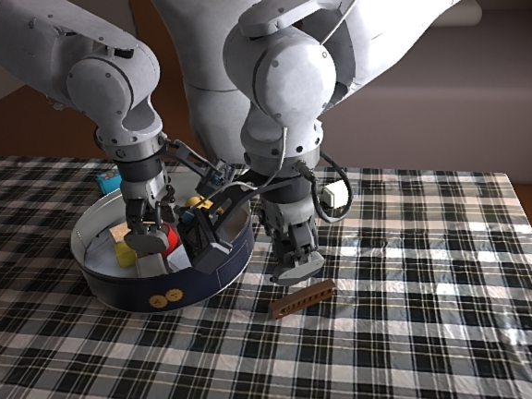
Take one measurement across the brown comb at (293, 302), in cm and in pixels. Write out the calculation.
Physical size ≈ 9.7 cm
Opposite edges: (269, 313), (335, 284)
Size in the image = √((335 - 269)² + (313 - 284)²) = 72 px
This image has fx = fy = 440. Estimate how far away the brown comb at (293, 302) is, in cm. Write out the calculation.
Distance from the camera = focal length × physical size / size in the image = 440 × 9.7 / 72 = 59.3 cm
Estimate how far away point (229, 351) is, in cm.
54.0
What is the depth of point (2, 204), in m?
0.826
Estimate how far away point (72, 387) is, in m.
0.511
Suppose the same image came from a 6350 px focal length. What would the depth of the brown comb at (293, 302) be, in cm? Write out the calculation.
Distance from the camera = focal length × physical size / size in the image = 6350 × 9.7 / 72 = 855.5 cm
